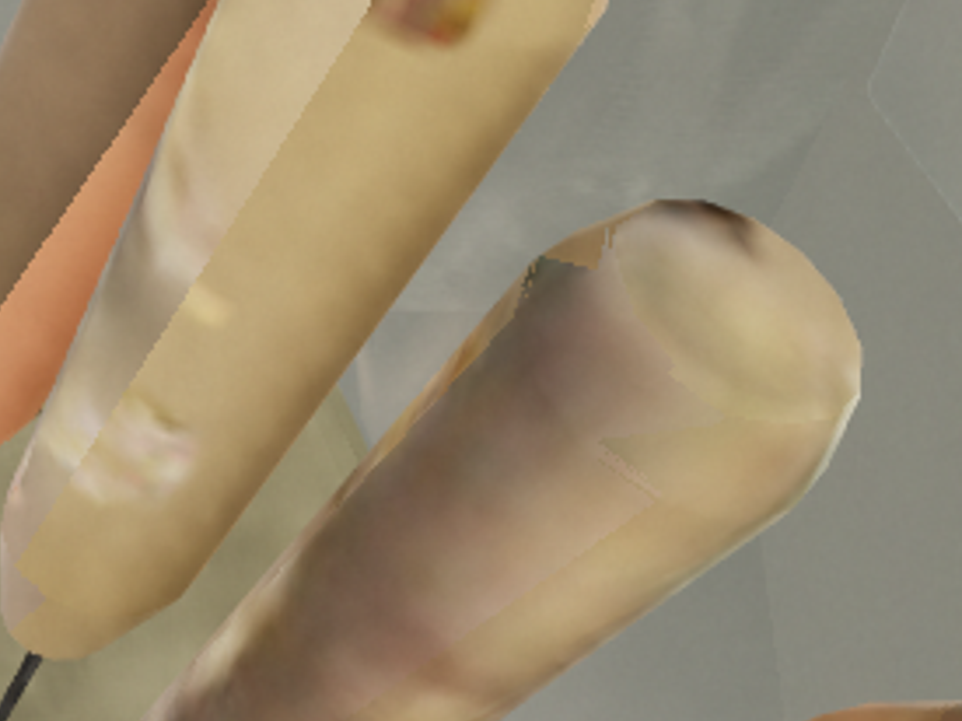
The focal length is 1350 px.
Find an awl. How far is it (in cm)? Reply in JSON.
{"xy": [564, 481], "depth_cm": 6.8}
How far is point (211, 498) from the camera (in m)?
0.115
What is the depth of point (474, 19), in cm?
7.3
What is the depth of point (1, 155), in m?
0.120
